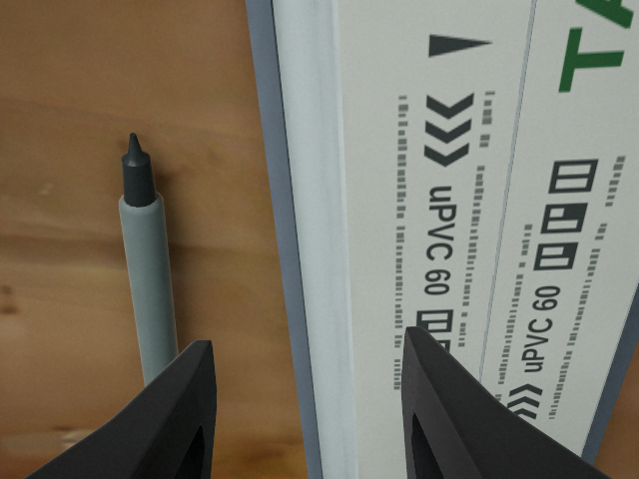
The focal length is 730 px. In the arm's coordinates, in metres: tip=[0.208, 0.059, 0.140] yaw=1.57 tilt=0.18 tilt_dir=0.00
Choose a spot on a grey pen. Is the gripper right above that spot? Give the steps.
Grey pen: at (146, 264)
Going straight down, the gripper lands at: (311, 100)
Offset right in the image ≈ -0.052 m
Offset up in the image ≈ -0.056 m
Image right, in the arm's axes = (cos(yaw), sin(yaw)) = (cos(1.57), sin(1.57)) = (0.001, 1.000)
Image up, in the arm's axes = (-sin(yaw), cos(yaw)) = (-1.000, 0.001)
Move = offset right * image right + offset up * image up = -0.052 * (0.001, 1.000) + (-0.056) * (-1.000, 0.001) = (0.056, -0.052) m
New position = tip + move = (0.208, 0.059) + (0.056, -0.052) = (0.264, 0.007) m
Length of the move = sqrt(0.056^2 + (-0.052)^2) = 0.076 m
Lined up (within 0.02 m)? 0.076 >= 0.02, so no
